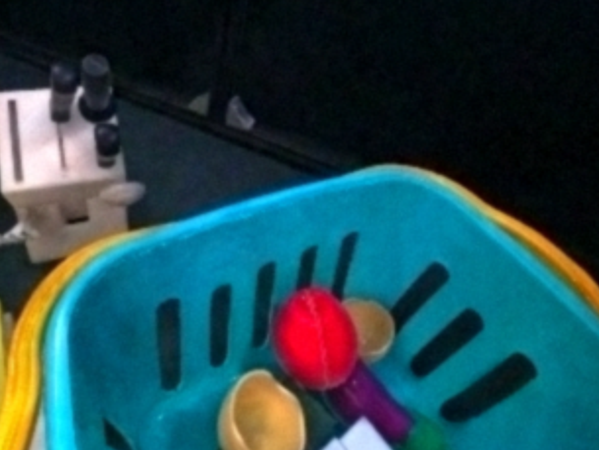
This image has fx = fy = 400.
pixel (543, 40) camera distance: 12 in.
pixel (476, 323) camera depth: 15 in.
depth to pixel (24, 83): 16 in.
depth offset pixel (397, 61) relative to pixel (169, 382): 3 in.
the hollow tan half shell located at (273, 427) depth value: 9 in.
distance from the hollow tan half shell located at (273, 427) to pixel (397, 61): 12 in.
pixel (108, 126) range from camera: 7 in.
direct distance pixel (431, 285)–pixel (543, 40): 9 in.
